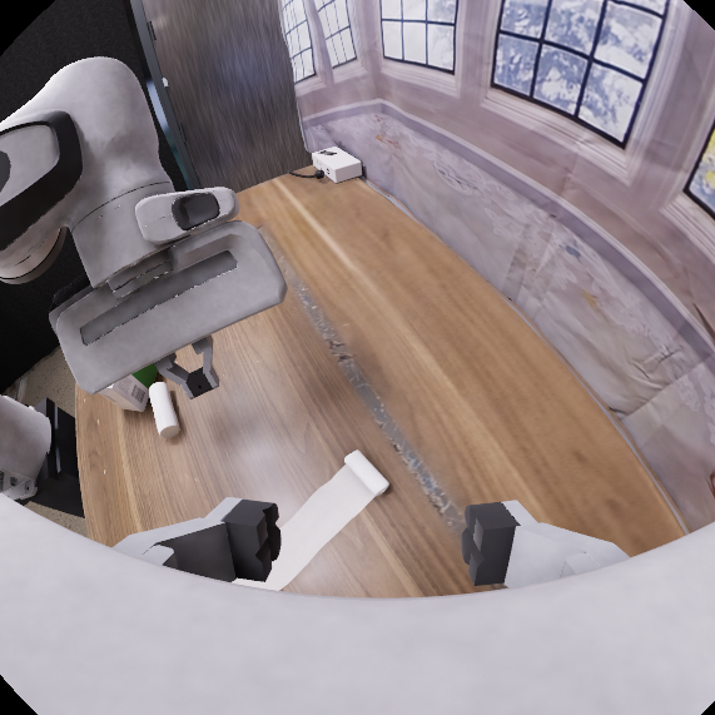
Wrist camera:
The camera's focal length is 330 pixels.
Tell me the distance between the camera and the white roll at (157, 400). 15.8 inches
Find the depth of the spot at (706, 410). 8.1 inches
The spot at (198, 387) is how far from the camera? 10.1 inches
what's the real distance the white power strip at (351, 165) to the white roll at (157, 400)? 25.0 inches
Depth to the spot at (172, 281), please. 8.4 inches
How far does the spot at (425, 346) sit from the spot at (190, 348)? 14.0 inches
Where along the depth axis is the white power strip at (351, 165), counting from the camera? 27.0 inches
